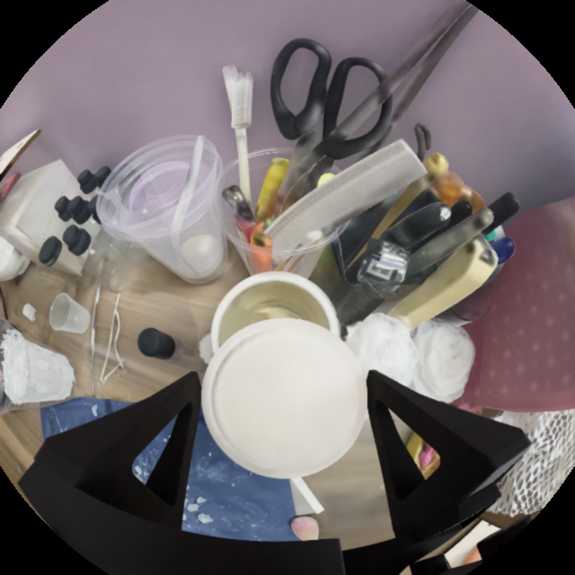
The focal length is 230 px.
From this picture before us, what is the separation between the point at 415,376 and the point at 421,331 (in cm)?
3.5

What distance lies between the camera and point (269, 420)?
93 mm

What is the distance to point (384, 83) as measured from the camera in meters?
0.075

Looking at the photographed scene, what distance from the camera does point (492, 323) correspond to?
0.160 metres

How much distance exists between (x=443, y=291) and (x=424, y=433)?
0.090 m

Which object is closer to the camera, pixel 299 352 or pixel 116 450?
pixel 116 450

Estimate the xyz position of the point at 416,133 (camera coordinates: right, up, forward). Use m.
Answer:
(0.080, 0.096, 0.107)

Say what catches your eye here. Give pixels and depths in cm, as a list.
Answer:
- small cup (75,316): 17.4 cm
- cream round lid (278,415): 9.4 cm
- clear plastic cup (163,171): 13.8 cm
- white brush (238,85): 10.1 cm
- black scissors (318,104): 9.6 cm

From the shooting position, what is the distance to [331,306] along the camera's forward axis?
14.1 centimetres

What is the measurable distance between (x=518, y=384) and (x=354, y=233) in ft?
0.649

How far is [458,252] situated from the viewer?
0.100 metres

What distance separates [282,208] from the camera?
157mm

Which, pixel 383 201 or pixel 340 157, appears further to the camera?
pixel 383 201

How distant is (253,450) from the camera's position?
8.7cm

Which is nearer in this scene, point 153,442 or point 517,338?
point 517,338

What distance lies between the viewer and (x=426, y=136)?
10.5 centimetres

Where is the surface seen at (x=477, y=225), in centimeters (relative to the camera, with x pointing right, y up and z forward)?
(9.3, 3.0, 8.4)

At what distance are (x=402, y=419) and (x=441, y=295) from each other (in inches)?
3.27
